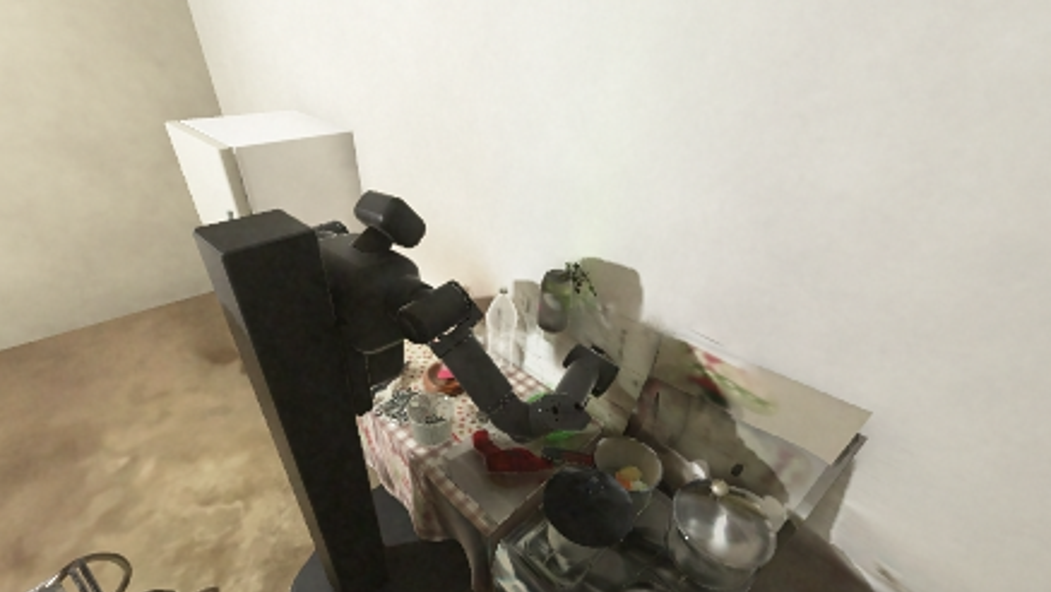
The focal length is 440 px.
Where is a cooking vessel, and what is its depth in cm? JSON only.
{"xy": [609, 456], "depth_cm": 128.9}
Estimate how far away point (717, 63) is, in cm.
87.4
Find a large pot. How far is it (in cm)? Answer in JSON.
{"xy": [677, 545], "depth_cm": 106.1}
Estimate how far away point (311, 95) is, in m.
2.058
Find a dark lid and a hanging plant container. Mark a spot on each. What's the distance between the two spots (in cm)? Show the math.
Dark lid: at (609, 518), depth: about 98.5 cm
Hanging plant container: at (559, 316), depth: about 136.5 cm
Gap across the image: about 48.0 cm
Depth gap = 136.5 - 98.5 = 38.0 cm
Distance = sqrt(gap across the image^2 + depth gap^2) = sqrt(48.0^2 + 38.0^2) = 61.2 cm
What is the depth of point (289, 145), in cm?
177.1
